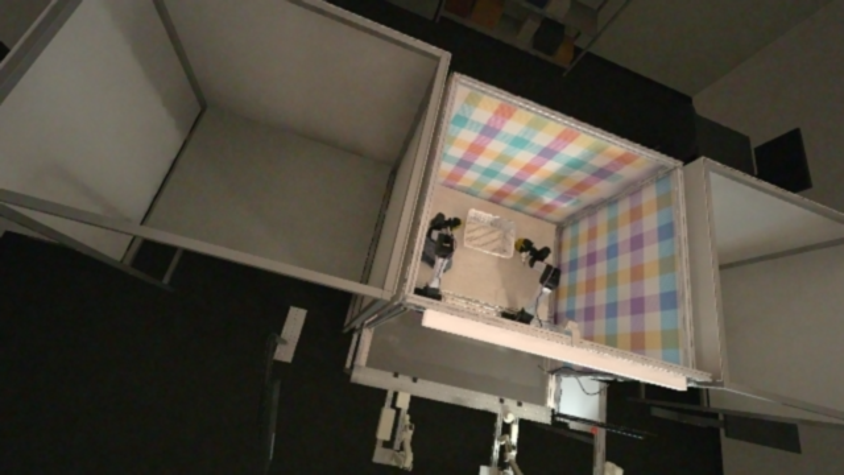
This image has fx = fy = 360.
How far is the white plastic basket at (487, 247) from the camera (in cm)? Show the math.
Real size: about 34.1 cm
Edges: (464, 226), (514, 240)
Size in pixels = sqrt((514 - 464)^2 + (240 - 226)^2) = 52 px
Depth = focal length * real size / size in pixels = 360 * 34.1 / 52 = 236.1 cm
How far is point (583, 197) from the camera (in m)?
2.301
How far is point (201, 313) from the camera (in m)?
2.525
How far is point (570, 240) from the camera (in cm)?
255.3
